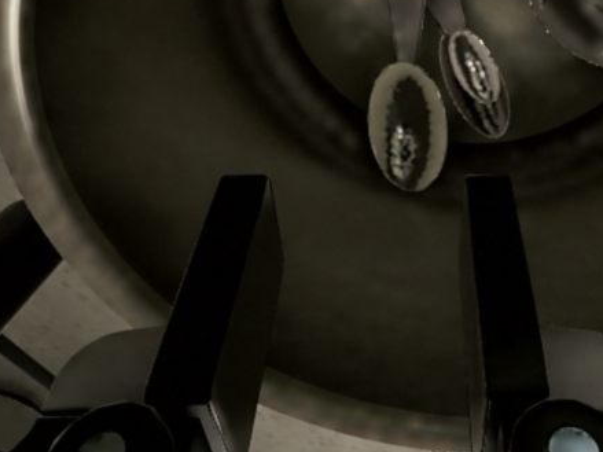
the point at column 539, row 272 depth estimate: 7.6 in.
camera depth of the point at column 423, row 283: 7.9 in.
camera depth of the point at column 440, row 329: 7.5 in.
the point at column 513, row 143 depth (from camera): 8.6 in.
range to the point at column 235, row 129: 7.8 in.
nearer the camera, the point at column 87, row 125 or the point at column 236, row 210: The point at column 236, row 210.
point-to-point distance the point at column 513, row 143–the point at column 236, row 210: 6.1 in.
